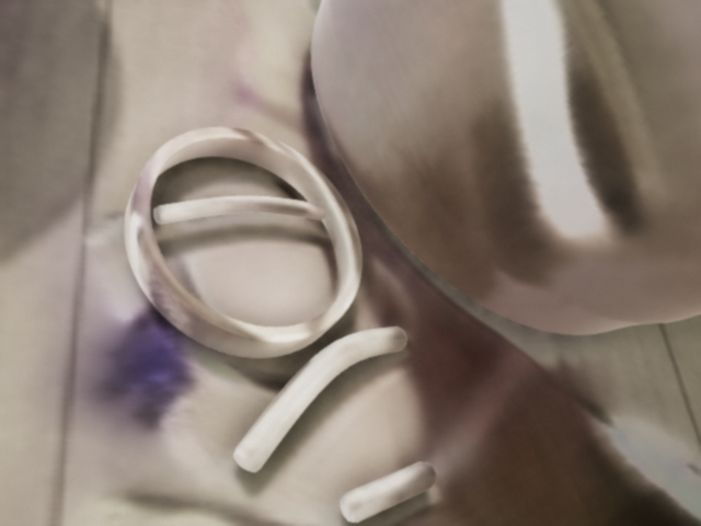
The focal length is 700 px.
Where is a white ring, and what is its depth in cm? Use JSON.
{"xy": [246, 146], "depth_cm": 23.8}
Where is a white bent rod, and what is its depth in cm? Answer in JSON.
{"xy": [344, 357], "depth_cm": 21.2}
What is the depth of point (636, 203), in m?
0.18
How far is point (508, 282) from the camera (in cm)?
23.3
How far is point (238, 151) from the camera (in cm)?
24.1
